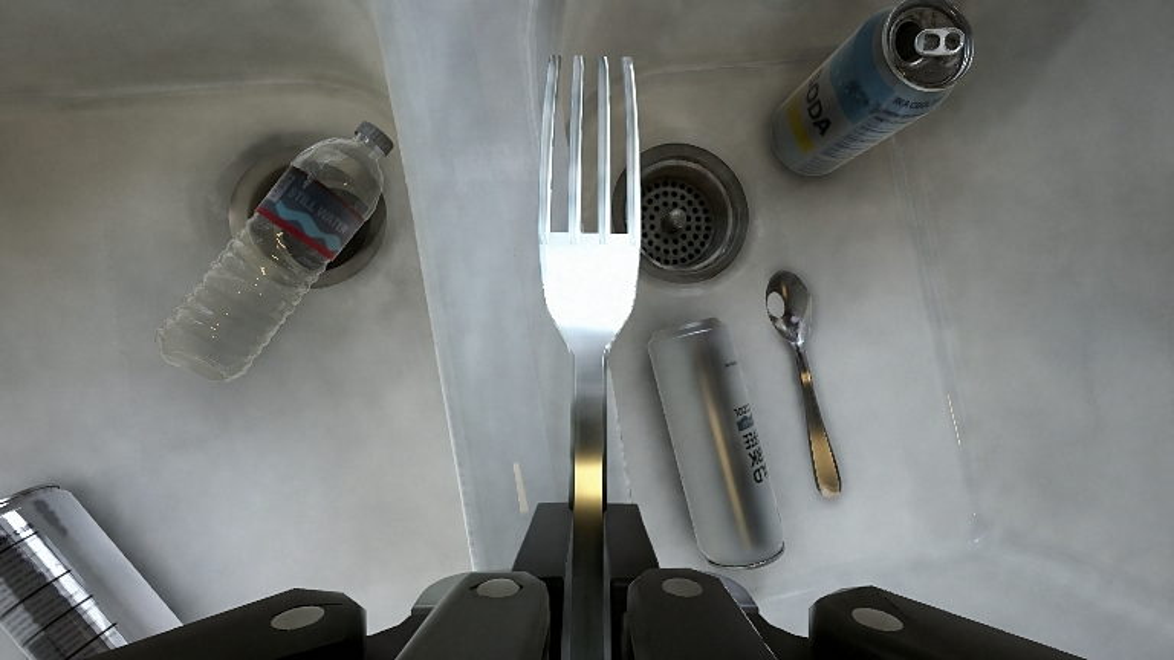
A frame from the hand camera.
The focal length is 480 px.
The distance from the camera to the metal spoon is 36 centimetres.
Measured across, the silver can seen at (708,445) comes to 5 centimetres.
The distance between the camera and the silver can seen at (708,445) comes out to 30 centimetres.
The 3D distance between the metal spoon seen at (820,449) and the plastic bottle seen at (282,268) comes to 40 centimetres.
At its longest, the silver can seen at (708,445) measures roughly 16 centimetres.
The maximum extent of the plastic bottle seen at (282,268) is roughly 19 centimetres.
